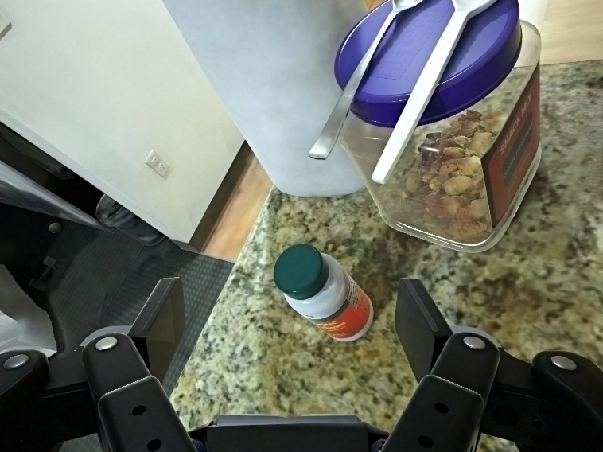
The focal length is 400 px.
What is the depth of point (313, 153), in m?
0.25
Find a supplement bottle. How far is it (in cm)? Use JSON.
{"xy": [347, 307], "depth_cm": 30.8}
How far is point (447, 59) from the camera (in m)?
0.22
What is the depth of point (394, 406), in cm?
30.7
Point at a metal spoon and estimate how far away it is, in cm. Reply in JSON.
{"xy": [333, 131], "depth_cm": 24.6}
